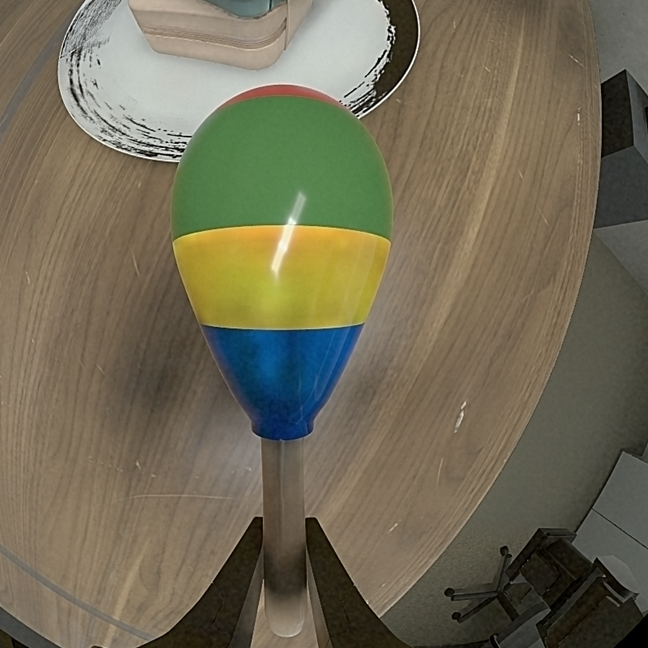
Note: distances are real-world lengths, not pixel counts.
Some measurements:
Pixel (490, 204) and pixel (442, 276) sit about six centimetres from each other.
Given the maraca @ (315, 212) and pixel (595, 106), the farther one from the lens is pixel (595, 106).
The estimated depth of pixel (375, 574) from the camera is twenty-one centimetres.
